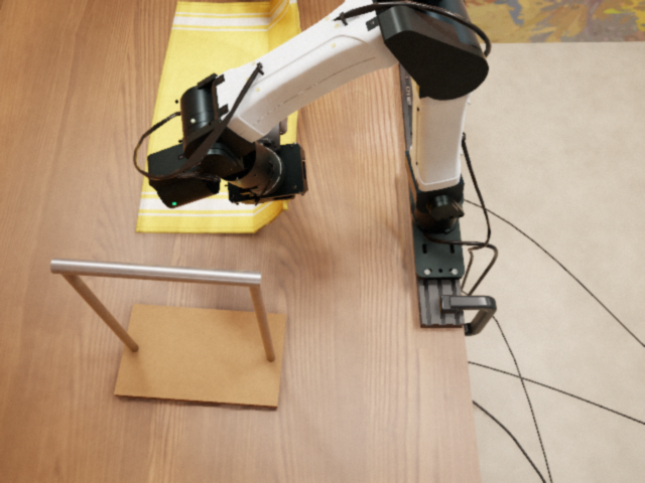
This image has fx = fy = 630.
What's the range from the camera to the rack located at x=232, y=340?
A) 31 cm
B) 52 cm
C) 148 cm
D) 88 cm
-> D
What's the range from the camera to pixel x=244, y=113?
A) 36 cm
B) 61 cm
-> B
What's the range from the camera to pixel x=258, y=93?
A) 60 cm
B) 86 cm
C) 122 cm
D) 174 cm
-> A
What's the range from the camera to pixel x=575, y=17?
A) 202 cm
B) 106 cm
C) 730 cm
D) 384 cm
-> A
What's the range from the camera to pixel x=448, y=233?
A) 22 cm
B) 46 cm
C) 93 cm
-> C
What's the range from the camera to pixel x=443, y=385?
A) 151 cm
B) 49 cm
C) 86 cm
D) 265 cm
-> C
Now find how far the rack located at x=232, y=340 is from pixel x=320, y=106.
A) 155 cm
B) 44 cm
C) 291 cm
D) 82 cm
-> B
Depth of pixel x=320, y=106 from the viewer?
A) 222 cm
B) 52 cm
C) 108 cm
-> C
